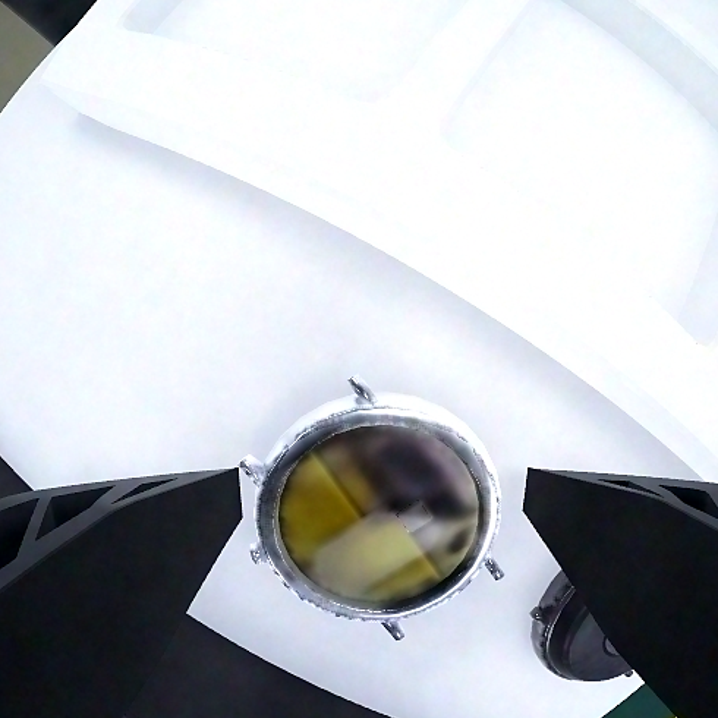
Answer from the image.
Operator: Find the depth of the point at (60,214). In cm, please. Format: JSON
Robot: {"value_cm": 8.8}
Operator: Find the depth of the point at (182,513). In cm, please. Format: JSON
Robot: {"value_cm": 5.8}
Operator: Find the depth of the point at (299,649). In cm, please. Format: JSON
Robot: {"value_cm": 9.6}
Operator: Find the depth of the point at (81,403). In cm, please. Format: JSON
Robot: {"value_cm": 9.1}
